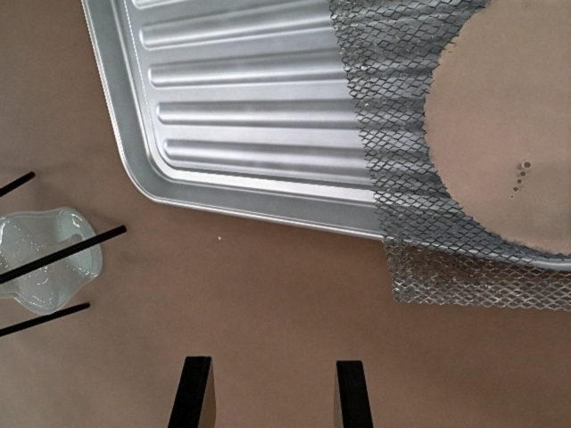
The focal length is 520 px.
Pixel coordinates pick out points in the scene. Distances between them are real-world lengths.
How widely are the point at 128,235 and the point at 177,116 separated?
118mm

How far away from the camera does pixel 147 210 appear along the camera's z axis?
335 mm

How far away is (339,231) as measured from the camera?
0.221 meters

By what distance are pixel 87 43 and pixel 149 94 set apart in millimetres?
60

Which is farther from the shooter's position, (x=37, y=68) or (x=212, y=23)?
(x=37, y=68)

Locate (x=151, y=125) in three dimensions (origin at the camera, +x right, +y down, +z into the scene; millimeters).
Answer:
(-77, -51, 299)

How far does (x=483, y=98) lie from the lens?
0.537ft

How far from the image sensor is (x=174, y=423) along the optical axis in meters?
0.119

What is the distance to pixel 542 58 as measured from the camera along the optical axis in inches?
5.89

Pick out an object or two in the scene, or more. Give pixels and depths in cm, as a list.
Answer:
- black tripod (50, 259): 32.8 cm

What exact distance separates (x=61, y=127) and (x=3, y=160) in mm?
115

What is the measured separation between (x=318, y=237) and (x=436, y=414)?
0.100m

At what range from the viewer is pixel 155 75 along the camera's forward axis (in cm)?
27.7

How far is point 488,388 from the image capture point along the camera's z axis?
0.223 m

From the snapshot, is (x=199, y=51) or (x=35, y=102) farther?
(x=35, y=102)

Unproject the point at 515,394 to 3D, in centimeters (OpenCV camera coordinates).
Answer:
(9.5, 7.5, 21.6)

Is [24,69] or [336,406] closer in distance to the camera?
[336,406]

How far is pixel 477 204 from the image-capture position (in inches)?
6.97
